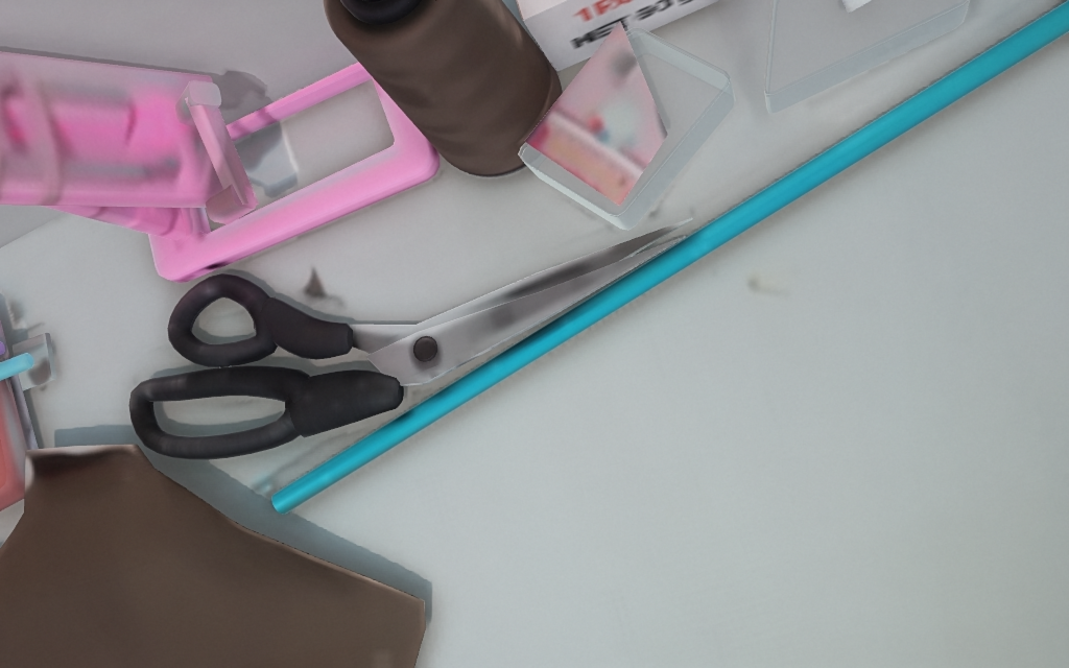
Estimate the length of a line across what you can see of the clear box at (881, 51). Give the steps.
Physical size ≈ 7.4 cm
Endpoints: (766, 103), (965, 15)
Apparent size = √((965 − 766)² + (103 − 15)²) = 218 px
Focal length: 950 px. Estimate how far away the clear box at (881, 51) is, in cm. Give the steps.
Depth = focal length × physical size ÷ apparent size = 950 × 7.4 ÷ 218 = 32.2 cm
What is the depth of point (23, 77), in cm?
33.4
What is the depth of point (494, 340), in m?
0.371
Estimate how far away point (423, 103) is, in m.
0.323
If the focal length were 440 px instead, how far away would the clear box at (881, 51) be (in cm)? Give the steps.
Depth = focal length × physical size ÷ apparent size = 440 × 7.4 ÷ 218 = 14.9 cm
